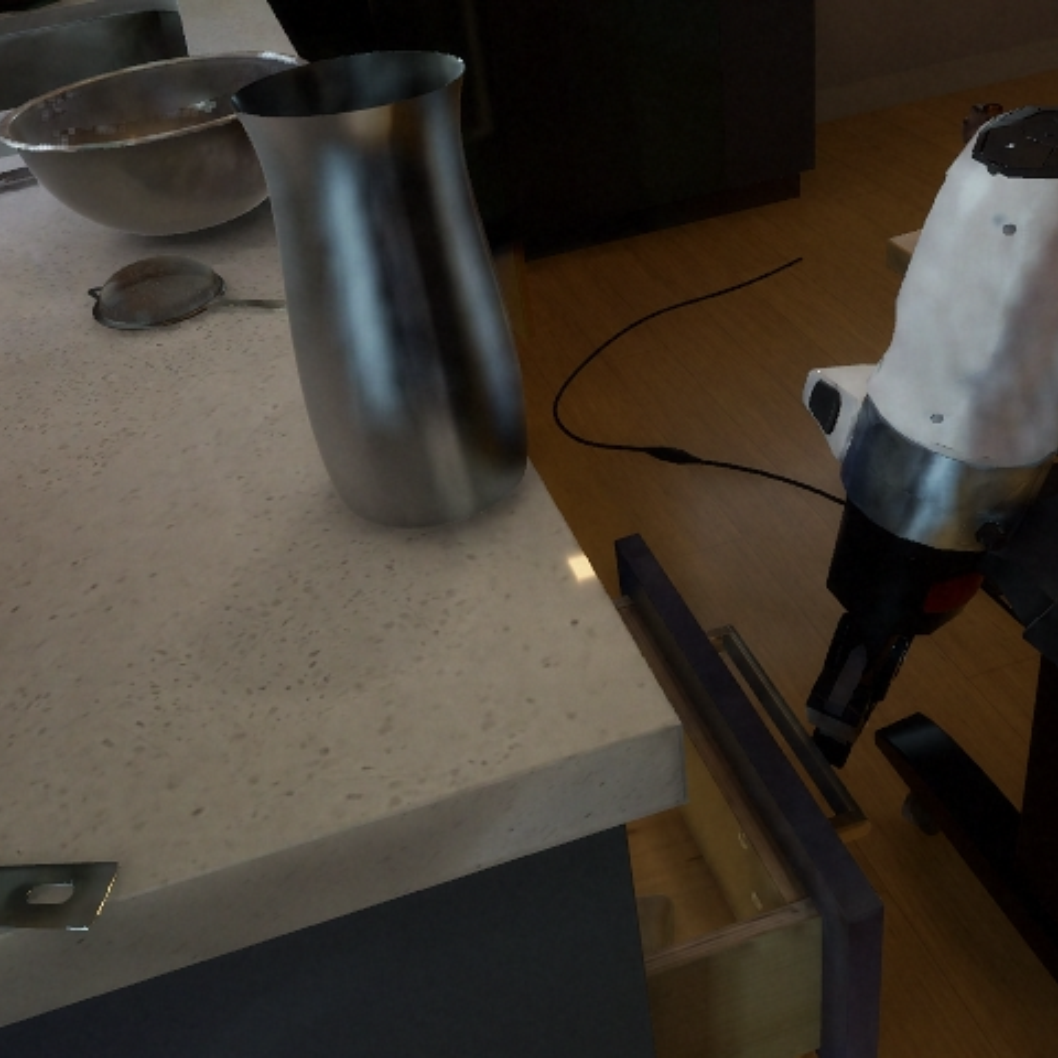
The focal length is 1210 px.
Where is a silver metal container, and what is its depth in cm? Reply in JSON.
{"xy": [411, 378], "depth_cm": 42.7}
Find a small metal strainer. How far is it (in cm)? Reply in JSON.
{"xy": [175, 285], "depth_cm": 66.3}
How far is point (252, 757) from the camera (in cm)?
37.7
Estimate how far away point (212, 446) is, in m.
0.543
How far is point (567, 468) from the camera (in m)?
2.210
